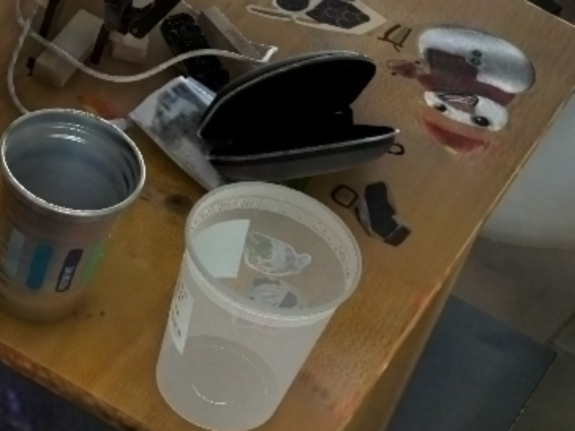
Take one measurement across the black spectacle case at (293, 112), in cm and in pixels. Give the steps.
Physical span: about 8.5 cm
Opposite edges: (280, 60), (309, 175)
Apparent span = sqrt((309 - 280)^2 + (175 - 60)^2) = 119 px
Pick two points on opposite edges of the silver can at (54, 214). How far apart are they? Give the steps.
Physical span: about 8.2 cm
Opposite edges: (0, 184), (105, 243)
Apparent span = sqrt((105 - 0)^2 + (243 - 184)^2) = 120 px
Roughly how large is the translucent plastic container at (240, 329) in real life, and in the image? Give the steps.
Physical span: about 16.7 cm
Opposite edges: (170, 405), (308, 195)
Apparent span = sqrt((308 - 170)^2 + (405 - 195)^2) = 251 px
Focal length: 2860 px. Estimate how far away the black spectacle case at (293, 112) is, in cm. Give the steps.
Distance from the camera = focal length * physical span / apparent span = 2860 * 8.5 / 119 = 204.3 cm
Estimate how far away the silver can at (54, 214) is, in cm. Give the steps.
Distance from the camera = focal length * physical span / apparent span = 2860 * 8.2 / 120 = 195.4 cm
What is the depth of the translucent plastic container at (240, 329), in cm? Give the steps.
Distance from the camera = focal length * physical span / apparent span = 2860 * 16.7 / 251 = 190.3 cm
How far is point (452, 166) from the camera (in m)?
2.14
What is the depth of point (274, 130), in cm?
206.0
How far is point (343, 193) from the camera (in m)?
2.10
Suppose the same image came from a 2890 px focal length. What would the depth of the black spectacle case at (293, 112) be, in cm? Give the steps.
Distance from the camera = focal length * physical span / apparent span = 2890 * 8.5 / 119 = 206.4 cm
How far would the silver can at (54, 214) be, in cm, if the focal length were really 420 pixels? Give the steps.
Distance from the camera = focal length * physical span / apparent span = 420 * 8.2 / 120 = 28.7 cm
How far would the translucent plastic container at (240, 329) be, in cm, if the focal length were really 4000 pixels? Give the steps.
Distance from the camera = focal length * physical span / apparent span = 4000 * 16.7 / 251 = 266.1 cm
